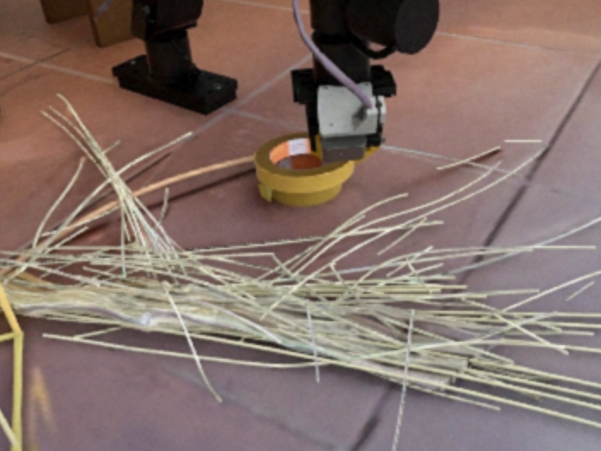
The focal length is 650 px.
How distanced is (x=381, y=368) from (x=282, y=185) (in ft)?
0.808

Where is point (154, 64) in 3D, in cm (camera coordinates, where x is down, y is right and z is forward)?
(-22.4, -20.2, 91.9)

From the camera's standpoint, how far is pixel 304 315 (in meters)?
0.548

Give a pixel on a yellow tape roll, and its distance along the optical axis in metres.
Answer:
(301,144), 0.750 metres

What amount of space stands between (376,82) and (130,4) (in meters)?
0.648

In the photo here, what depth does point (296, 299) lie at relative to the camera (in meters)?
0.542

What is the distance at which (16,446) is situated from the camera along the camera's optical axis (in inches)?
18.59

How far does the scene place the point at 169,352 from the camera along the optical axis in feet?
1.784

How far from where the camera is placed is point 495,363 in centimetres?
50.3

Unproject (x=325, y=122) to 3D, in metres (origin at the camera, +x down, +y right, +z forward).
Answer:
(-0.095, 0.023, 0.606)

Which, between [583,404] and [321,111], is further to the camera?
[321,111]

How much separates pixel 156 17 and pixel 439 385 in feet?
1.974

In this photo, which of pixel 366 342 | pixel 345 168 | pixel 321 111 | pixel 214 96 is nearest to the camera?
pixel 366 342

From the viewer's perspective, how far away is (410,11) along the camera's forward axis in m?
0.546

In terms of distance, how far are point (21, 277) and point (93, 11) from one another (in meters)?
0.651

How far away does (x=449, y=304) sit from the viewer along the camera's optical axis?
572mm

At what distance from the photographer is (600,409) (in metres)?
0.468

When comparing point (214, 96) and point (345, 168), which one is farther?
point (214, 96)
